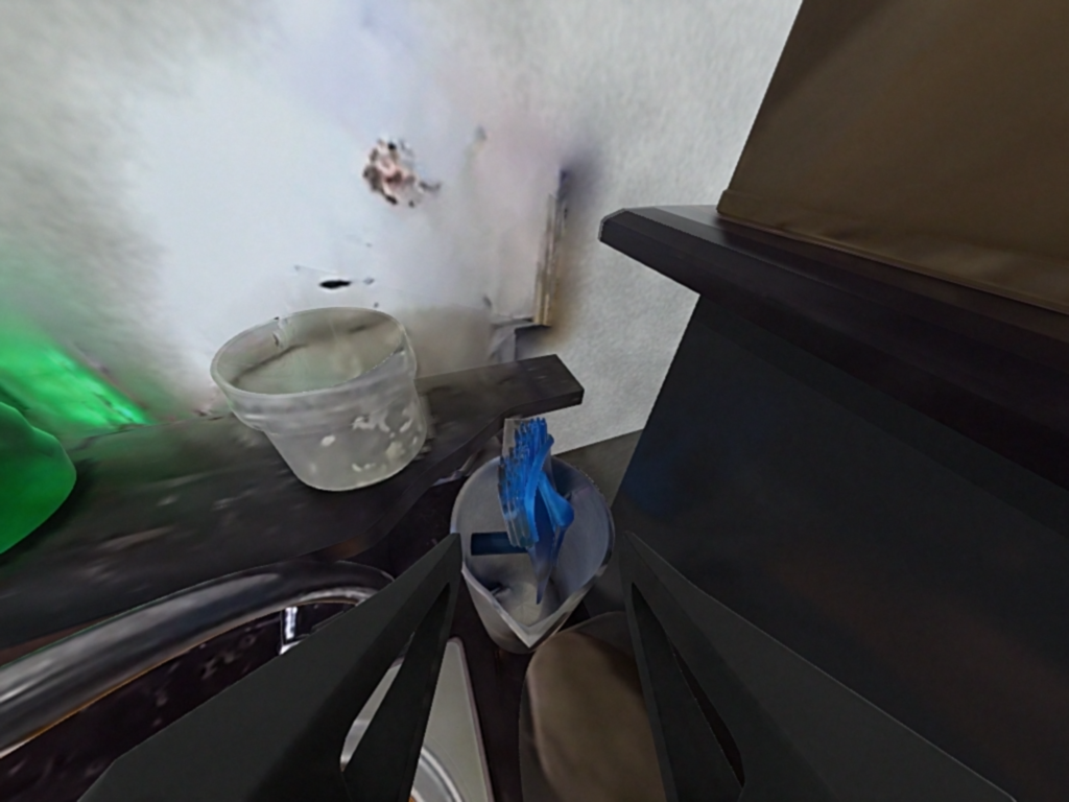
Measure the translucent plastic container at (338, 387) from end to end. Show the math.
Real span ≈ 10.8 cm
Endpoints: (299, 311), (343, 489)
Apparent span = sqrt((343 - 299)^2 + (489 - 311)^2) = 183 px
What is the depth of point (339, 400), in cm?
14.4
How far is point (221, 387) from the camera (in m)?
0.134
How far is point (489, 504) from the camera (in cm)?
22.8
